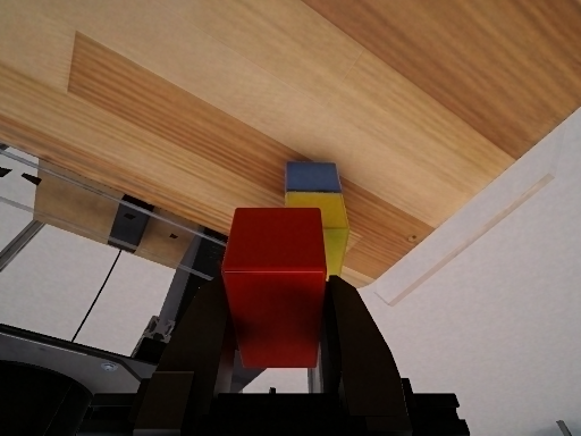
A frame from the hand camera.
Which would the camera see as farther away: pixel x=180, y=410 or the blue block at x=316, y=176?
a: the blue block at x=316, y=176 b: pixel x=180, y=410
a: the blue block at x=316, y=176

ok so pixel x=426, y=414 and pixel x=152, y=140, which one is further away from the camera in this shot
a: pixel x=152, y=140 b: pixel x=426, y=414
a: pixel x=152, y=140

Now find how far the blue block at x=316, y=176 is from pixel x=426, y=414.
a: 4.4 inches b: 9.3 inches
a: 4.4 inches

